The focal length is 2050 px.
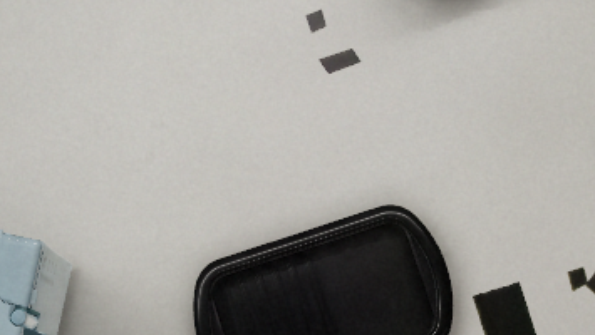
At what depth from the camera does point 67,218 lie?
2094 millimetres

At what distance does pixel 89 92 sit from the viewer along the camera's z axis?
6.932 feet

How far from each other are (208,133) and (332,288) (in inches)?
8.07

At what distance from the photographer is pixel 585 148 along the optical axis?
2087 mm

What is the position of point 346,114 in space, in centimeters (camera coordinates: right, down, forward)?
(5.0, -5.4, 210.0)

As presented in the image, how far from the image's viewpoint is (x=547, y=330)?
81.08 inches

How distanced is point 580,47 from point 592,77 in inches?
1.32

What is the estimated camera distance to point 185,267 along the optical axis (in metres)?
2.082

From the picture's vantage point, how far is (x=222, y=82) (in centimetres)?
211.0

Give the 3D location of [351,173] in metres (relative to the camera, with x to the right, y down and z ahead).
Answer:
(0.055, 0.006, 2.091)

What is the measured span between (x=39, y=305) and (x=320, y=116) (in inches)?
14.44

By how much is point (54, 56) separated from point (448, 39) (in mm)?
406

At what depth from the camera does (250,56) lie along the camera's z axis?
6.933ft

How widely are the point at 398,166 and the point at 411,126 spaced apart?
4.4 centimetres

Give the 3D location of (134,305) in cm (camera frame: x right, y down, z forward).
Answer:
(-16.5, 14.0, 207.8)

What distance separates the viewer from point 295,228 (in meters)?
2.084

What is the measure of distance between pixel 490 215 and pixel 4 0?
54.8cm

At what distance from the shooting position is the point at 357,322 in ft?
6.777
